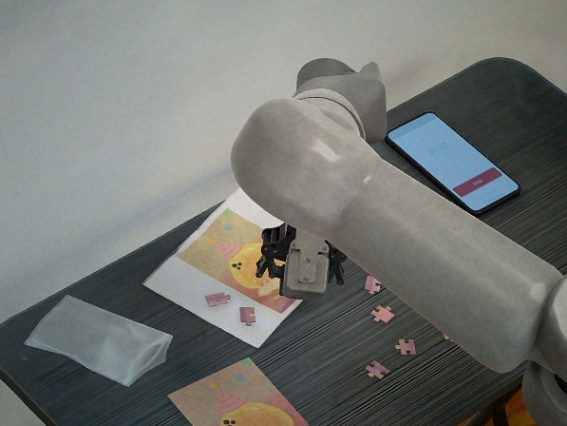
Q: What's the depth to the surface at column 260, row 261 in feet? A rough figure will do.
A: Depth: 8 feet.
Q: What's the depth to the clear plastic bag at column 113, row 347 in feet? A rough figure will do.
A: Depth: 8 feet.
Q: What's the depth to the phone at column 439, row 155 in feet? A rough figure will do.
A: Depth: 9 feet.
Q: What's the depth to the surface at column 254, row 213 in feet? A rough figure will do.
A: Depth: 9 feet.
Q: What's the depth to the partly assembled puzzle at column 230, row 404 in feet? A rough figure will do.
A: Depth: 8 feet.
